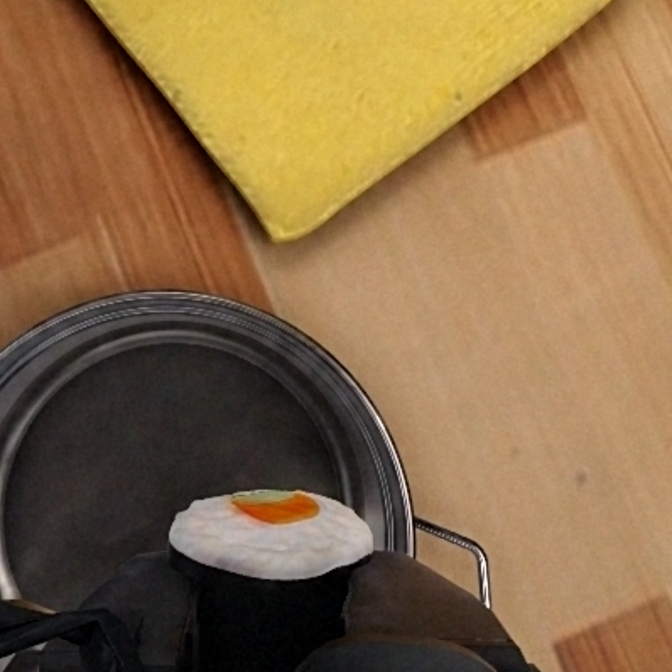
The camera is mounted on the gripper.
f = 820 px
dist the point at (76, 262) to the yellow cloth at (323, 44) (metres): 0.079
closer one (the point at (29, 578), the point at (341, 581)): point at (341, 581)
the yellow cloth at (323, 44) camera range (metres): 0.189
the point at (76, 262) z-depth (metres): 0.191
the point at (22, 659) camera distance (metres): 0.106
point-to-point distance the point at (233, 169)–the point at (341, 581) (metres): 0.098
